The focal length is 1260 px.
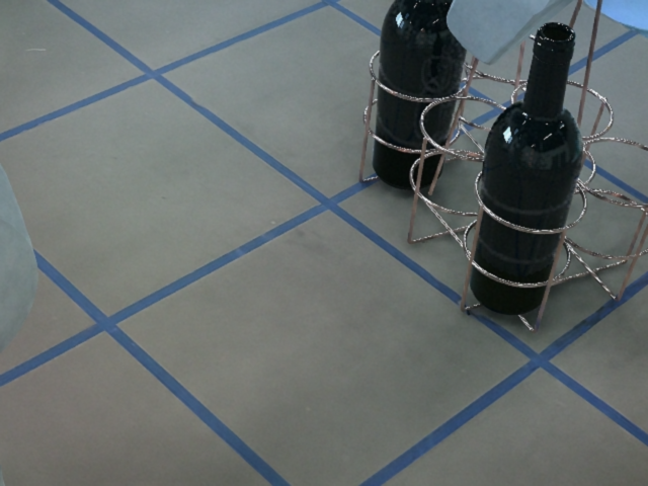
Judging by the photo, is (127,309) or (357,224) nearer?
(127,309)

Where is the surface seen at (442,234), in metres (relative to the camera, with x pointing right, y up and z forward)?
(0.103, 0.007, 1.086)

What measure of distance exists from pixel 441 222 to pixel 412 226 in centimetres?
4.5

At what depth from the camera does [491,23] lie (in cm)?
67.0

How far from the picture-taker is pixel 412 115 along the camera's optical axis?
1.058m

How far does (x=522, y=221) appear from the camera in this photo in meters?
0.938

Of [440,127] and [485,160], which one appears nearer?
[485,160]

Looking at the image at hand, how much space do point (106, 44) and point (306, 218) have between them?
31.6 centimetres

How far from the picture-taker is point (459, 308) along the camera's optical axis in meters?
1.024

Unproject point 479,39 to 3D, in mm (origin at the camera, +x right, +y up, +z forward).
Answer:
(84, 110, 683)

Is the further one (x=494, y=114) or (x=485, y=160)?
(x=494, y=114)

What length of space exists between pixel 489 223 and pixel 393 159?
0.164 metres

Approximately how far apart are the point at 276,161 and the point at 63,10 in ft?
1.039

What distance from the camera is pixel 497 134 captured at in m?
0.918

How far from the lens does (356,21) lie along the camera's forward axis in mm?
1335

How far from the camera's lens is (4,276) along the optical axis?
18.42 inches

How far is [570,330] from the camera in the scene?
101.8cm

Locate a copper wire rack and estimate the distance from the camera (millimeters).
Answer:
[579,186], 974 millimeters
